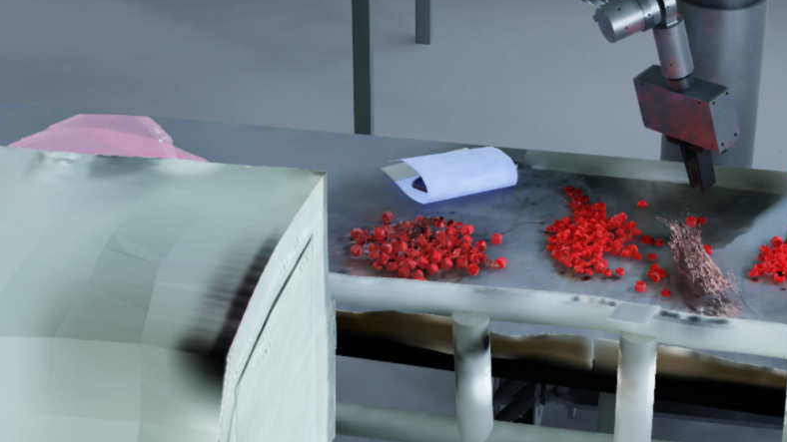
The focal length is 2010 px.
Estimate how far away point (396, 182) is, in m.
3.00
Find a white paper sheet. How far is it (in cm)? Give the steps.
Location: (468, 177)
Edges: (397, 184), (514, 163)
Size in the image = √((514 − 397)² + (184 − 163)²) = 119 px
True size ≈ 17.6 cm
Distance from the camera = focal length × true size / size in the image = 2010 × 17.6 / 119 = 297.3 cm
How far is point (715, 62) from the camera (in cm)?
327.8
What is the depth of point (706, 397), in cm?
252.7
